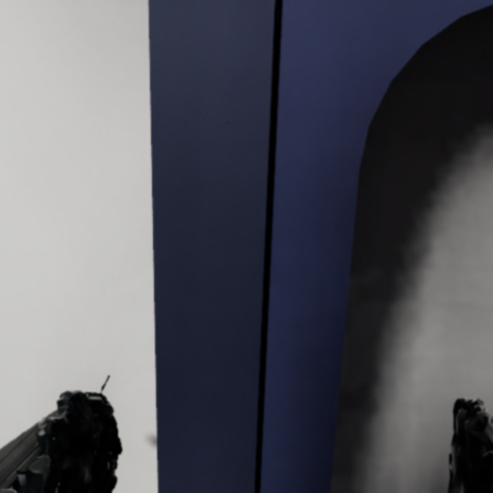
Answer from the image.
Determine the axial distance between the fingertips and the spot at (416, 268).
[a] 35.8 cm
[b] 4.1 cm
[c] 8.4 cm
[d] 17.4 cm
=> b
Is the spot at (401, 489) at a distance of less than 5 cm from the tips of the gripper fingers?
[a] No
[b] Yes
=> a
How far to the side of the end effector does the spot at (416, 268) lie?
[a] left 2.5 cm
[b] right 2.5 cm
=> b
